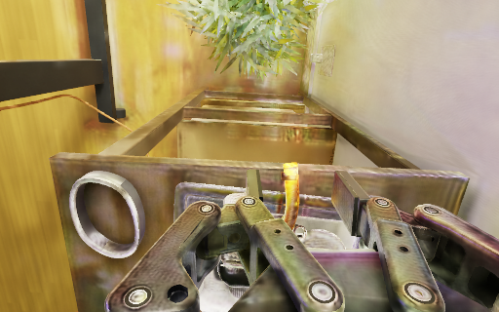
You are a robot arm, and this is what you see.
**Question:** Which is further off, the empty tape roll or the potted plant? Return JSON.
**Answer:** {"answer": "potted plant"}

**Question:** the empty tape roll, width
Use m. Return JSON.
**Answer:** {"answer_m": 0.057}

